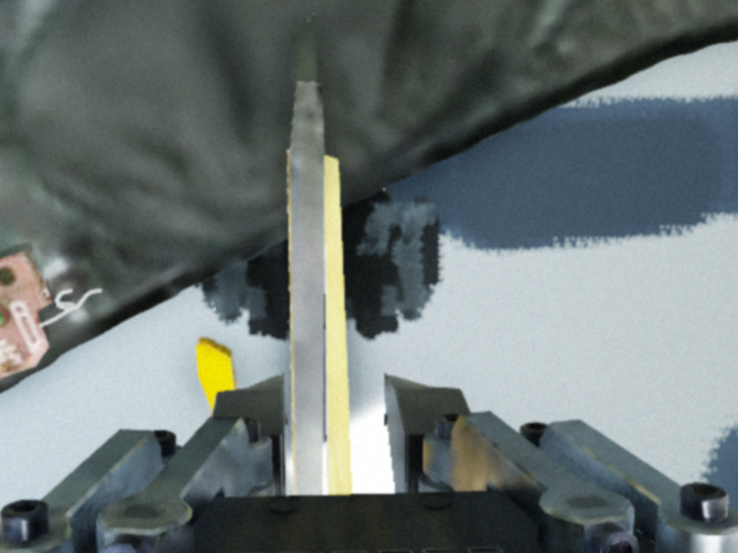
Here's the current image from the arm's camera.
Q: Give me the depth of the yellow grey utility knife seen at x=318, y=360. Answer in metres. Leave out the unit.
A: 0.256
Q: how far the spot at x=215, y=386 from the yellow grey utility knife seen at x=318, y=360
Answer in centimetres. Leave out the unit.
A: 2.6
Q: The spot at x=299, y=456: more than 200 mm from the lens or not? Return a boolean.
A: true
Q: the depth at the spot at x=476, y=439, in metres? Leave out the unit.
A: 0.155
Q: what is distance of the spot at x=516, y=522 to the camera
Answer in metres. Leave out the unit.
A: 0.139
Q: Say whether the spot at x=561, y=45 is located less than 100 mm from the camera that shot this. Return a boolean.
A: false
